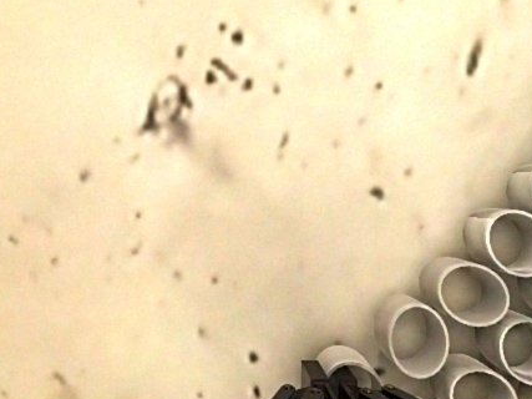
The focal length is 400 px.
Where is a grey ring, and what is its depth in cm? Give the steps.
Position in the image: (430, 276)
Endpoints: (455, 318), (473, 263)
Size in the image = sqrt((473 - 455)^2 + (318 - 263)^2) = 58 px
True size: about 2.6 cm
Distance from the camera = focal length * true size / size in the image = 400 * 2.6 / 58 = 17.9 cm
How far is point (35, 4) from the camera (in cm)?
19.1
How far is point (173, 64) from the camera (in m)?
0.19
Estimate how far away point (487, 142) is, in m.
0.20
